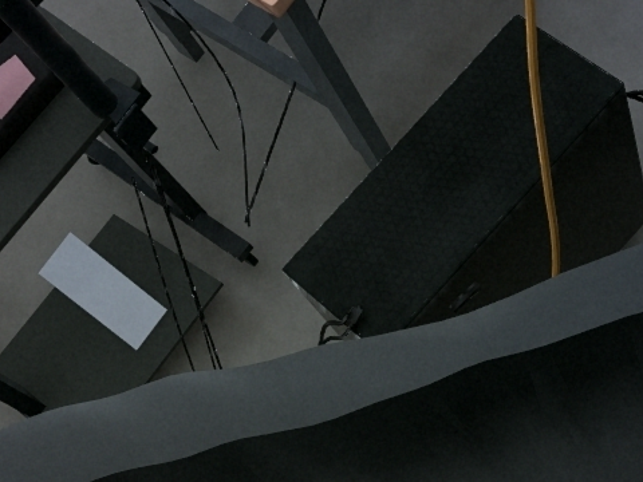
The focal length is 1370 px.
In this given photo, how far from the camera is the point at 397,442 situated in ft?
2.952

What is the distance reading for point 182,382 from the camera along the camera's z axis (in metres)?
0.862

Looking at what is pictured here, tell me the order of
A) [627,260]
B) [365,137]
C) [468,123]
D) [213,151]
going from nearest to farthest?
[627,260] → [468,123] → [365,137] → [213,151]

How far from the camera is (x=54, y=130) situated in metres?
1.964

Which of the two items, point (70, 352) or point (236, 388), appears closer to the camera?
point (236, 388)

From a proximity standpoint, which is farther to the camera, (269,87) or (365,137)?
(269,87)

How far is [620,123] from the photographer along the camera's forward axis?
7.429 ft

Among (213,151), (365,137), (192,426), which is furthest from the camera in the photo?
(213,151)

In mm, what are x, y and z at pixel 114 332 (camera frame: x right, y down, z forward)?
(-426, 189, 2821)

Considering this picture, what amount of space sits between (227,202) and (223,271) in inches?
6.26

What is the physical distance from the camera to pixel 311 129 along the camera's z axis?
2.978 metres

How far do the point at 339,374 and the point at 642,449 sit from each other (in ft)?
1.121

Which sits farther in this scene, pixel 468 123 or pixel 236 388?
pixel 468 123

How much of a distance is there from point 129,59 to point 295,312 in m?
0.789

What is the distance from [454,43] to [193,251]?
0.718 metres

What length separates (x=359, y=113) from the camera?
261.1cm

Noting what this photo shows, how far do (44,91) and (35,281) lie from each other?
1.145 metres

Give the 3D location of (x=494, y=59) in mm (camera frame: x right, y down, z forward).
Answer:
(286, -299, 2263)

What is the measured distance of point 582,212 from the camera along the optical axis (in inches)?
93.50

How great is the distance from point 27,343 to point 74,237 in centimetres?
24.7

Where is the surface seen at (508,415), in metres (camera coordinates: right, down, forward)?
(0.125, 0.117, 0.922)

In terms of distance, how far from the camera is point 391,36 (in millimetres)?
3008

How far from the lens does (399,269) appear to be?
7.113ft
